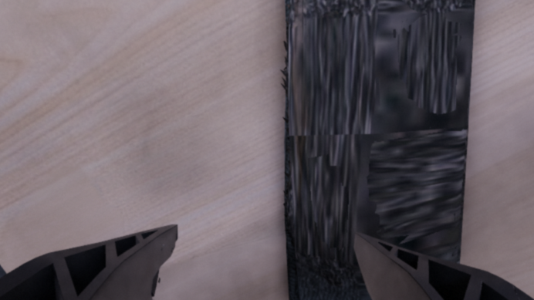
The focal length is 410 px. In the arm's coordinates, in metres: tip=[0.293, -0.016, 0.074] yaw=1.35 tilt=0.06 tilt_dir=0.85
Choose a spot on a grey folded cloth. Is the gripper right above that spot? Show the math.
Grey folded cloth: at (406, 88)
Going straight down, the gripper lands at: (259, 167)
Offset right in the picture ≈ 0.054 m
Offset up in the picture ≈ 0.037 m
Picture right, in the arm's axes = (cos(yaw), sin(yaw)) = (cos(1.35), sin(1.35)) = (0.219, 0.976)
Picture up, in the arm's axes = (-sin(yaw), cos(yaw)) = (-0.976, 0.219)
Move = offset right · picture right + offset up · picture up = 0.054 · (0.219, 0.976) + 0.037 · (-0.976, 0.219) = (-0.024, 0.061) m
Goal = tip + move = (0.293, -0.016) + (-0.024, 0.061) = (0.269, 0.045) m
Length of the move = √((-0.024)² + 0.061²) = 0.066 m
Lined up (within 0.02 m)? 0.066 ≥ 0.02, so no
